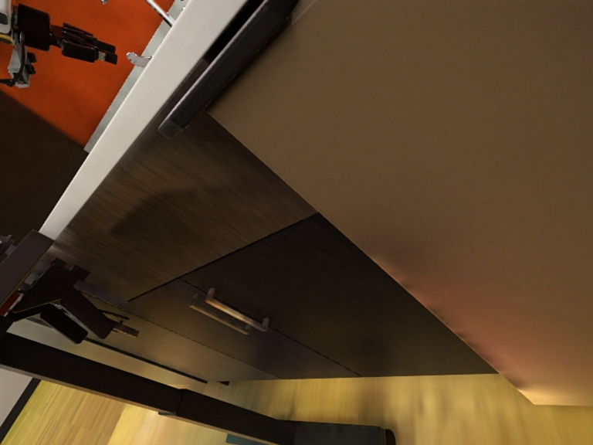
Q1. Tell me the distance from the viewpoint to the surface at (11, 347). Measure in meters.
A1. 0.508

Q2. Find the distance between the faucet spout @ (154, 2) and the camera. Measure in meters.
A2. 0.668

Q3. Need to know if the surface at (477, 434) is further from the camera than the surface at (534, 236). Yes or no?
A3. Yes.

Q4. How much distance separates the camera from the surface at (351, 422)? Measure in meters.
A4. 0.854

